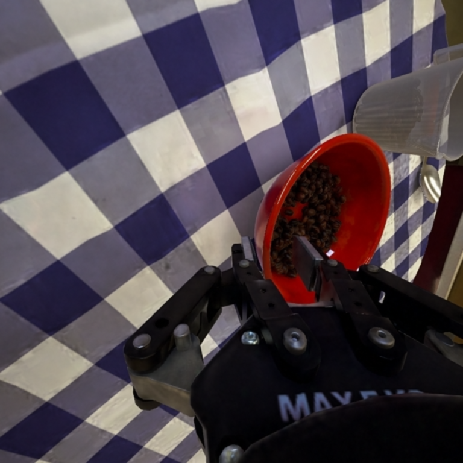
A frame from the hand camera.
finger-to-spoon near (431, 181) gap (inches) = 14.4
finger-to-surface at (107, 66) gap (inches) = 6.0
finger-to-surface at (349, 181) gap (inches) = 5.5
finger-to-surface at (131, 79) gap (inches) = 5.5
